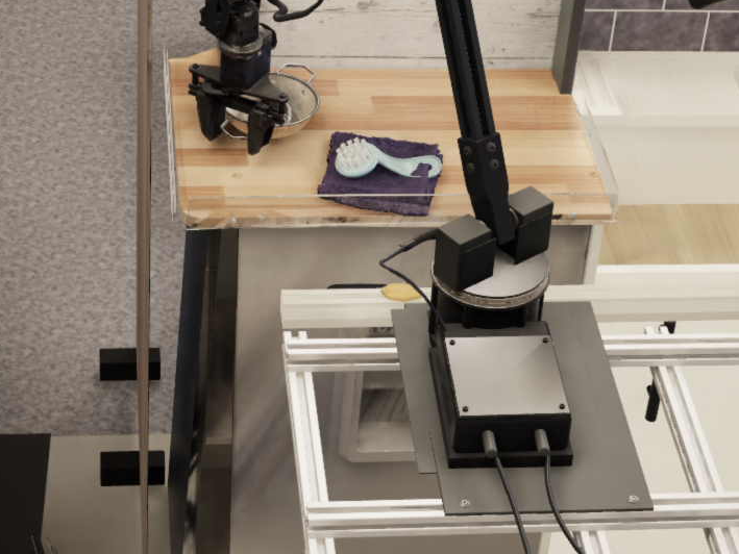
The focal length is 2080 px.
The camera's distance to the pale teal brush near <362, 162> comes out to 1.91m.
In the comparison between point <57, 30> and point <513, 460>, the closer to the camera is point <513, 460>.
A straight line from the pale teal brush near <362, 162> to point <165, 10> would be 1.48m long.
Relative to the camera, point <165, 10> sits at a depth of 3.32m.
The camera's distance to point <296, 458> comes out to 1.66m.
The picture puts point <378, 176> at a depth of 1.92m.
